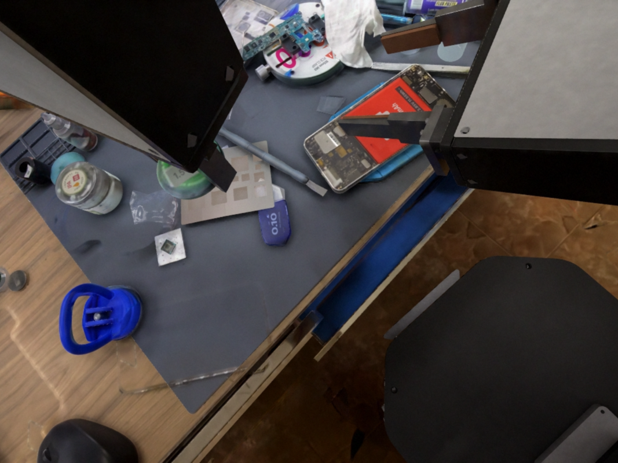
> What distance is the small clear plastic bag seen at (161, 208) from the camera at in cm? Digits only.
33.3
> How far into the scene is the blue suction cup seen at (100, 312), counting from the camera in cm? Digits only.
30.4
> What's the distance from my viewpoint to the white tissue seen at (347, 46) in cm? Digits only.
34.0
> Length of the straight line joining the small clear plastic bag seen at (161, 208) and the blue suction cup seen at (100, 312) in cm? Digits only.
11.7
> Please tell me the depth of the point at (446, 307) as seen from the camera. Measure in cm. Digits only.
65.6
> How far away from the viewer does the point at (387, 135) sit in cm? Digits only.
22.5
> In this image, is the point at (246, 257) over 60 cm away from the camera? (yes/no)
No
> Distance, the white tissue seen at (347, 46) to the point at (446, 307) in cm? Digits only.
54.1
